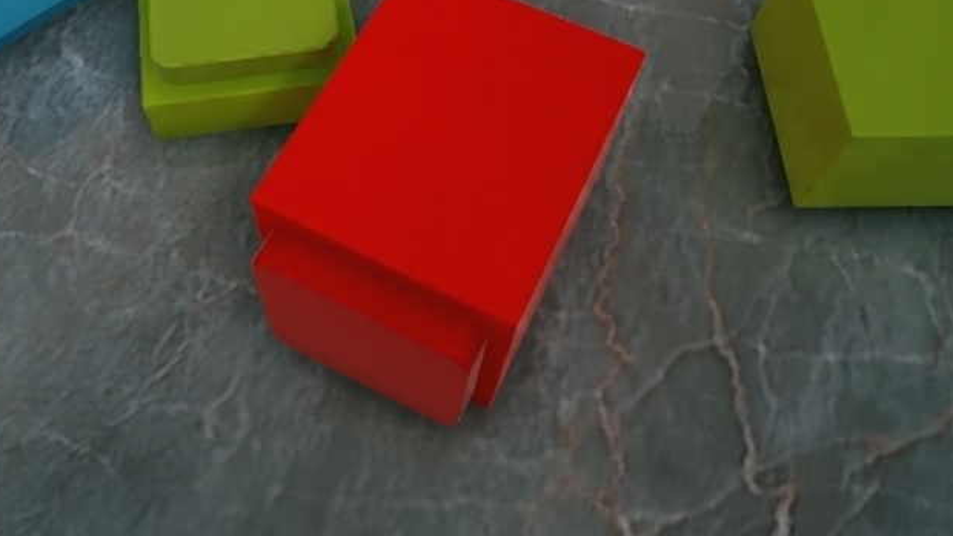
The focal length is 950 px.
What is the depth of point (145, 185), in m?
0.14
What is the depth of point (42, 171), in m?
0.14
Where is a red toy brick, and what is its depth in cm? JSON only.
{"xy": [389, 217], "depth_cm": 10.1}
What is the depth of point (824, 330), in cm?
12.8
